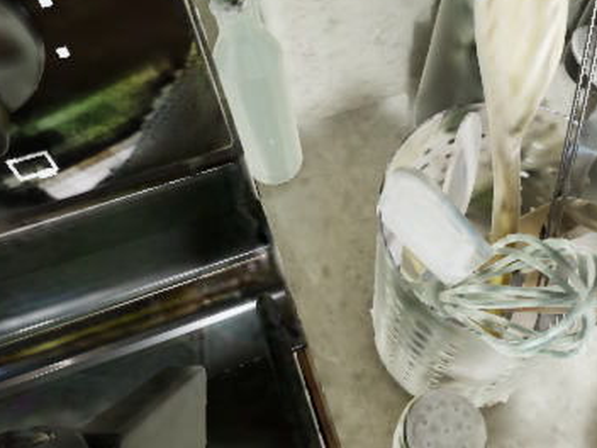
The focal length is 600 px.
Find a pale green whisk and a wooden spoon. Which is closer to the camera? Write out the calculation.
Pale green whisk: pixel (436, 294), depth ~ 29.8 cm
Wooden spoon: pixel (528, 24), depth ~ 21.9 cm
Comparison: 21.9 < 29.8
Answer: wooden spoon
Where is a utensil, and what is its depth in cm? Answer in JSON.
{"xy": [465, 140], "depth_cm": 28.3}
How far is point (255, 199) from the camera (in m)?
0.391
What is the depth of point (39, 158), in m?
0.227
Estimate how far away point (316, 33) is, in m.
0.415
